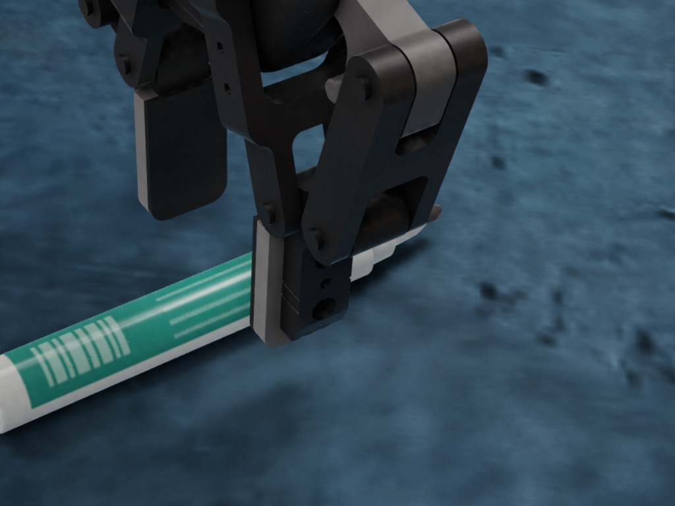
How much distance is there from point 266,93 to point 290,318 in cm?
5.7

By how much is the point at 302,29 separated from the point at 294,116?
0.026m

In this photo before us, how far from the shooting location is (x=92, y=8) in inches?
16.24

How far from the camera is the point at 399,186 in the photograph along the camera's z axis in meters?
0.359

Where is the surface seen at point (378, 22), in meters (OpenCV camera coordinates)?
(0.008, -0.043, 0.321)

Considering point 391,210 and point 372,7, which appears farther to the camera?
point 391,210

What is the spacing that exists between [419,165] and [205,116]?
0.095 metres

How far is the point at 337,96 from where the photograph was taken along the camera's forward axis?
32.7cm

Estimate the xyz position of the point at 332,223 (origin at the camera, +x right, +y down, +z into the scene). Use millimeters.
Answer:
(-1, -6, 347)

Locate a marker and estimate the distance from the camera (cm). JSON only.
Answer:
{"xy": [124, 348], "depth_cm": 40.7}

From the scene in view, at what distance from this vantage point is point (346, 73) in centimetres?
32.1

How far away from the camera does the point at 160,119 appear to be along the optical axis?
0.413 metres

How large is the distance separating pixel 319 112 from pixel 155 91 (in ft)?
0.211

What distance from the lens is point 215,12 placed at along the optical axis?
342 mm

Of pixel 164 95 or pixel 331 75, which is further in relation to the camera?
pixel 164 95

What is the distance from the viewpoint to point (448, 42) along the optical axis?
320 mm

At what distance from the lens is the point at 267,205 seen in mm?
368
